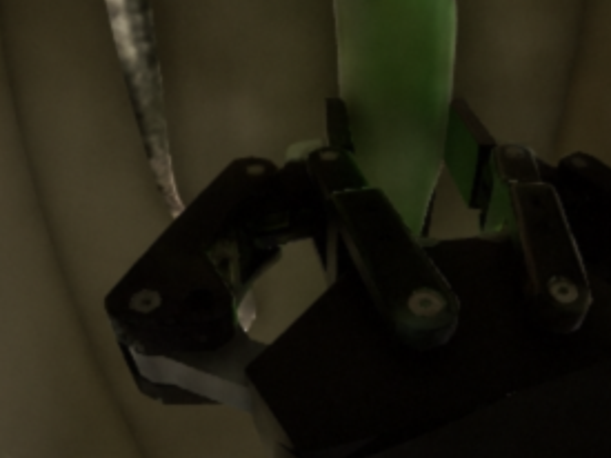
What's the depth to the surface at column 65, row 254? -> 0.227 m
Could you estimate how far the surface at column 556, row 321 is from the camera? -> 0.075 m
Camera-wise, the surface at column 381, row 127 or the surface at column 241, row 341, which is closer? -> the surface at column 241, row 341
Give me the depth of the surface at column 565, row 67. -> 0.174 m
Identify the one closer to the camera: the surface at column 445, row 256 or the surface at column 174, row 103. -> the surface at column 445, row 256
